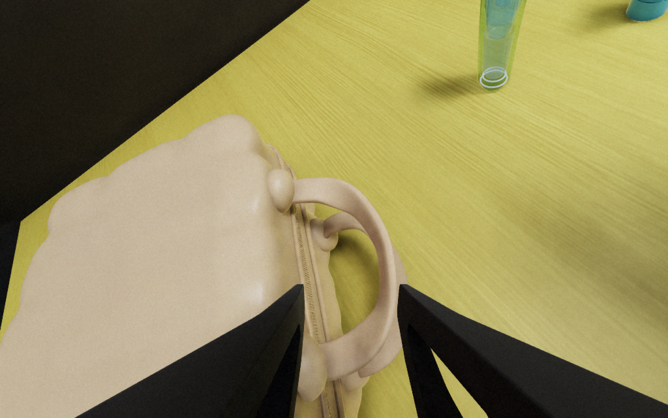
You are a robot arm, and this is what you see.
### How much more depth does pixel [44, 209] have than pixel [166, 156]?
0.34 metres

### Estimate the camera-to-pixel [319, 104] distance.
0.43 metres

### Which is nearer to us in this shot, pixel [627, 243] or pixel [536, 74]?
Pixel [627, 243]

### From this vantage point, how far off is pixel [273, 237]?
0.18 metres

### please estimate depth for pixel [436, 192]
0.29 metres

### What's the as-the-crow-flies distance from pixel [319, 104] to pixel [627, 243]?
0.37 metres

